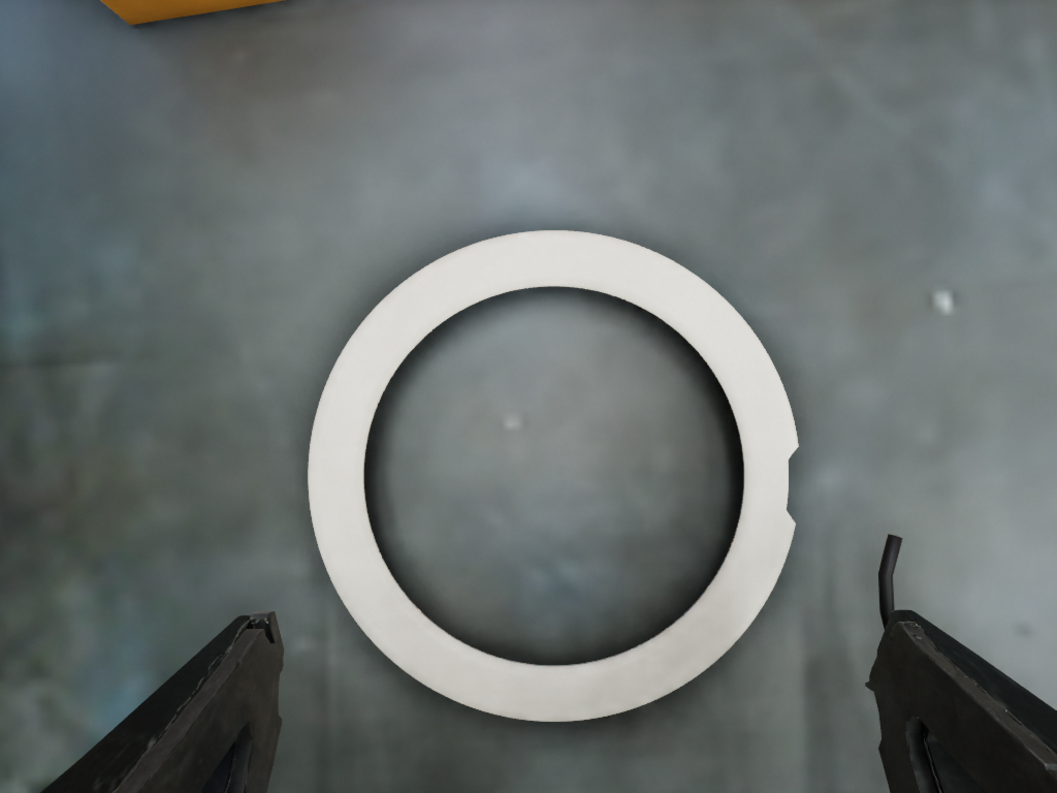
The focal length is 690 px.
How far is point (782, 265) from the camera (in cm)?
13.0
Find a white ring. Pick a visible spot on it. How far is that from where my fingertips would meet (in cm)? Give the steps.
Where the fingertips would meet: pixel (576, 643), depth ≈ 10.4 cm
White ring: pixel (453, 658), depth ≈ 12.1 cm
Ahead = object depth - fingertip depth = 12.1 - 10.4 = 1.7 cm
Right of the fingertips ≈ -2.0 cm
Down from the fingertips ≈ 0.9 cm
Distance = √(ahead² + right² + down²) = √(1.7² + (-2.0)² + 0.9²) = 2.8 cm
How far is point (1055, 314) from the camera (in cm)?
13.0
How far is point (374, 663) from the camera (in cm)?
13.1
